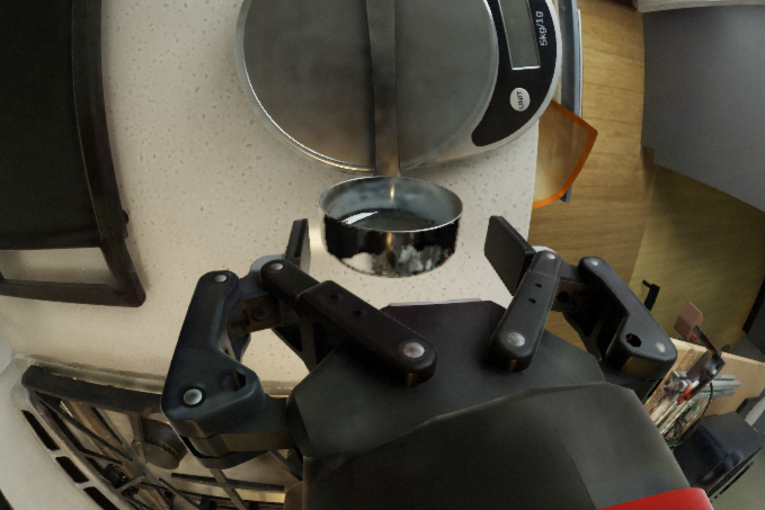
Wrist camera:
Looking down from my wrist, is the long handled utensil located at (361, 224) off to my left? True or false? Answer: True
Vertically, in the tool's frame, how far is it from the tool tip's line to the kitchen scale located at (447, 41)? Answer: Up: 9.1 centimeters
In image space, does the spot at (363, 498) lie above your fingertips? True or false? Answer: False
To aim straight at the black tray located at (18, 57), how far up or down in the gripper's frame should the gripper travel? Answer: Up: 12.4 centimeters
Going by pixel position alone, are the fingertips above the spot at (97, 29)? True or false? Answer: False
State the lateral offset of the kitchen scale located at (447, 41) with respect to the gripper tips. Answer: Right: 2.9 centimeters
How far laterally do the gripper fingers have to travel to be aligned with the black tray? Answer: Left: 28.5 centimeters
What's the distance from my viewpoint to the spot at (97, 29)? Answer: Approximately 16.9 centimeters
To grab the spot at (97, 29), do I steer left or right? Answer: Left
